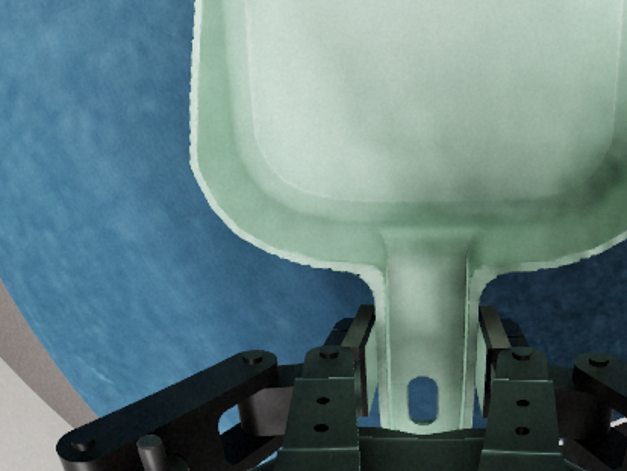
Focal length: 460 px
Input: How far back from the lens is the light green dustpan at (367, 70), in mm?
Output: 132
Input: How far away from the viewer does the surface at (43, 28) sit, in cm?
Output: 19.3
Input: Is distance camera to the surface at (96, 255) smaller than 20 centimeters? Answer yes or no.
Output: no
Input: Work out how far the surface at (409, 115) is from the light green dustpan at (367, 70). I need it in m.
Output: 0.019
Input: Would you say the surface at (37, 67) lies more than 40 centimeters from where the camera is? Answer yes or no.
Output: no
